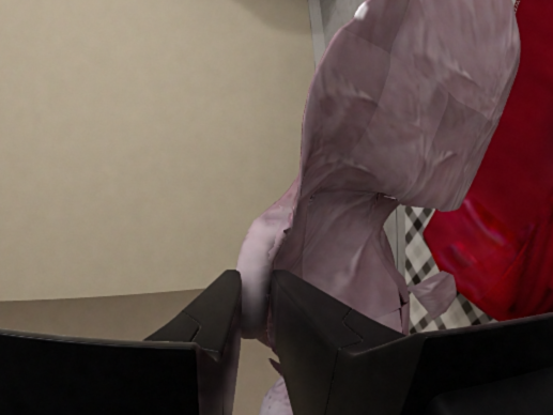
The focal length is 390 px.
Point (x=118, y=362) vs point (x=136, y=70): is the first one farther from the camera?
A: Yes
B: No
B: No
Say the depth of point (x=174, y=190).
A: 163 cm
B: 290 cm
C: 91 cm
A: 163 cm
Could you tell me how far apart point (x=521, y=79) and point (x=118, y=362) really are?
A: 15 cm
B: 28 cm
B: 28 cm
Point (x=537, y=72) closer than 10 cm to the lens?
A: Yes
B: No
B: No
